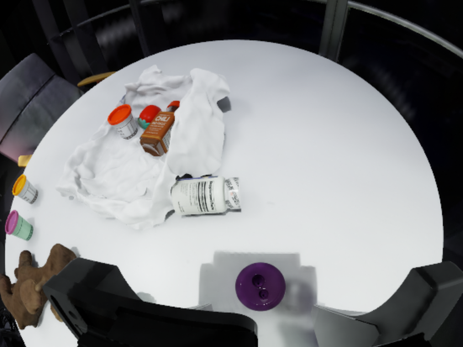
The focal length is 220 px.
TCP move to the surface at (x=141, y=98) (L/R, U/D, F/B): 24.6cm to the left, 19.3cm up, 29.9cm forward
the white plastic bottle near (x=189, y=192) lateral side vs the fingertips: Left
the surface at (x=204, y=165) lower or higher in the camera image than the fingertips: Higher
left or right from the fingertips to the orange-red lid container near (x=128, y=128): Left
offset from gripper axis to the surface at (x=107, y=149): 29.8cm to the left, 10.1cm up
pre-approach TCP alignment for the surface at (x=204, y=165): 8.2cm to the left, 6.8cm up
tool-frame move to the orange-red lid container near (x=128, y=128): 24.8cm to the left, 13.3cm up, 24.7cm forward
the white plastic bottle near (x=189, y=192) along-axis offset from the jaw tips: 12.4cm
